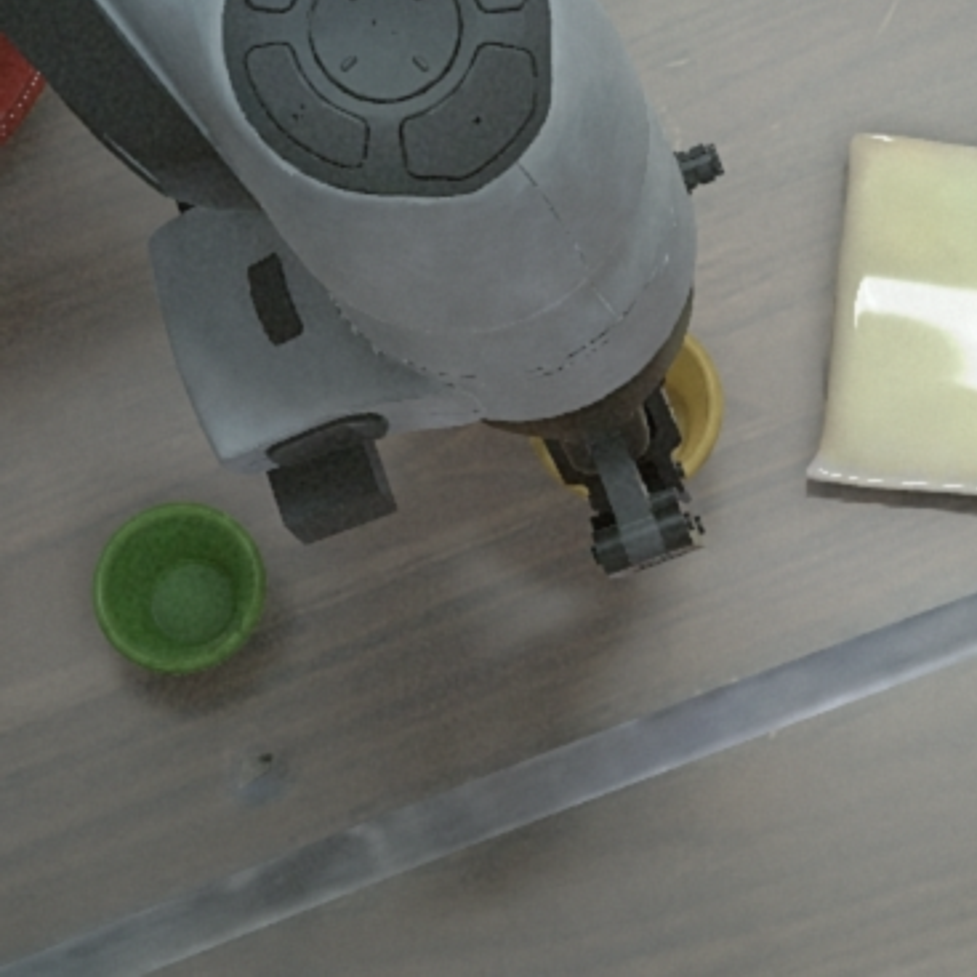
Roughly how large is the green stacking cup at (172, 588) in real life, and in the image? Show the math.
Actual size ≈ 5.0 cm
Edge pixels: (93, 588), (265, 588)
Size in pixels = 265 − 93 = 172 px
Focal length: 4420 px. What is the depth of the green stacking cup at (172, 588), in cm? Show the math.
Distance = focal length × actual size ÷ size in pixels = 4420 × 5.0 ÷ 172 = 128.5 cm
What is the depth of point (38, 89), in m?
1.284
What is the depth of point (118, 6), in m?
0.967
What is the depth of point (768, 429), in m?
1.296
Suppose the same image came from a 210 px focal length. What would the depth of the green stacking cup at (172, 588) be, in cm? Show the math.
Distance = focal length × actual size ÷ size in pixels = 210 × 5.0 ÷ 172 = 6.1 cm
